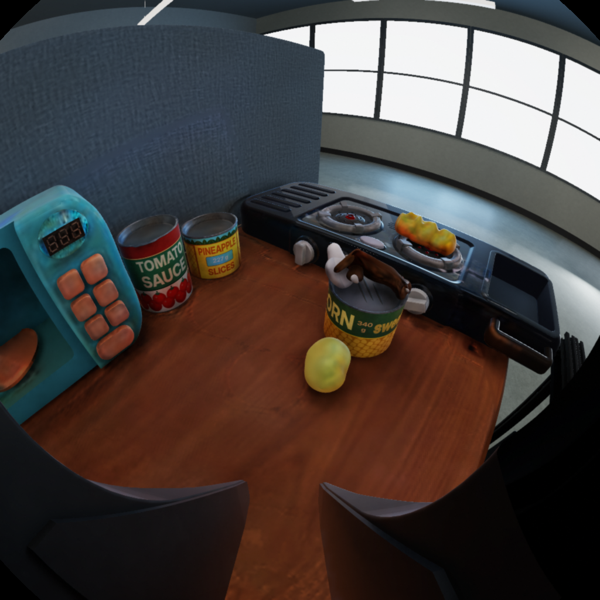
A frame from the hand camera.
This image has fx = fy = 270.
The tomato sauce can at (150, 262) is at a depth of 22.5 centimetres.
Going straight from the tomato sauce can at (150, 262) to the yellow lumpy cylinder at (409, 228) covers 27.8 centimetres.
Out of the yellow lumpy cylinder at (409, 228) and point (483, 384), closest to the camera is point (483, 384).
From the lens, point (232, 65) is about 27.0 centimetres away.
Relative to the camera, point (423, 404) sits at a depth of 19.4 centimetres.
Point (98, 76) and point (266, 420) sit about 36.4 centimetres from each other.
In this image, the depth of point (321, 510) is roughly 7.3 centimetres.
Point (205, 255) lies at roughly 28.7 centimetres from the camera.
